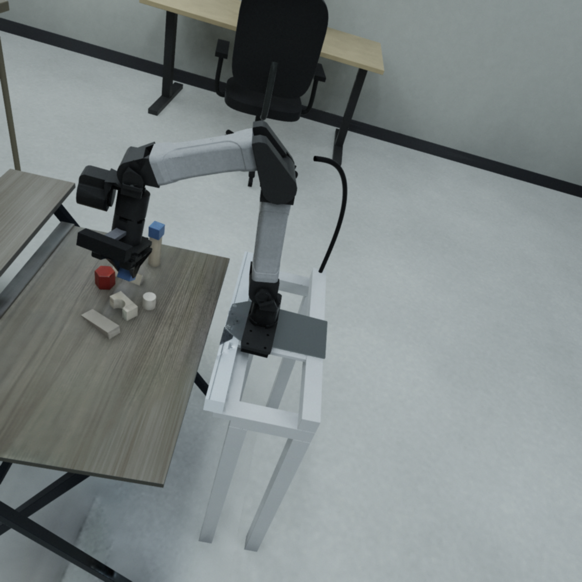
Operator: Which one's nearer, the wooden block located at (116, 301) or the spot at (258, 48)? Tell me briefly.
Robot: The wooden block located at (116, 301) is nearer.
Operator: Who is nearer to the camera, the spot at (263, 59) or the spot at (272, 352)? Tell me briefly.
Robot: The spot at (272, 352) is closer to the camera.
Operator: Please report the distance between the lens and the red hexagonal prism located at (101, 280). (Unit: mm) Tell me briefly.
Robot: 1058mm or so.
